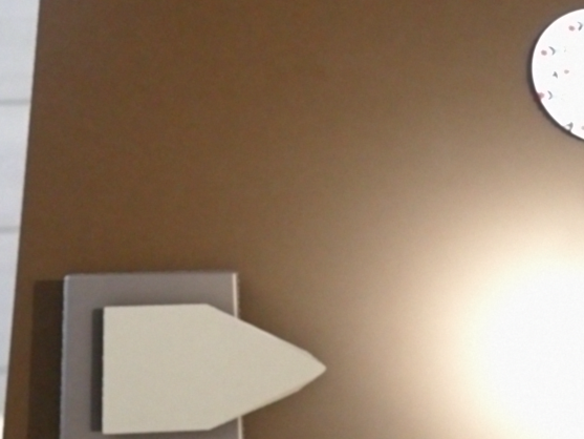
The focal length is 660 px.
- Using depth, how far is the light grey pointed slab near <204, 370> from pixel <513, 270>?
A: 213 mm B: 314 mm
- A
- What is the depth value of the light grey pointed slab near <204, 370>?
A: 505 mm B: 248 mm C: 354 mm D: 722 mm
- C
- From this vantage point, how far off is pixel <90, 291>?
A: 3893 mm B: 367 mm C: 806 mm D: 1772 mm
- B
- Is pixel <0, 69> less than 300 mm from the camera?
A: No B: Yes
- A
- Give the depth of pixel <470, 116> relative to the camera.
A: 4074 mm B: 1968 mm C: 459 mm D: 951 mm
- C
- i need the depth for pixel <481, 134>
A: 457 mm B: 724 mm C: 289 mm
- A
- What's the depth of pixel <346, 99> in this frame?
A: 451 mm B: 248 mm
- A
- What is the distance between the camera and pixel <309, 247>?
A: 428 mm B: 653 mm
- A
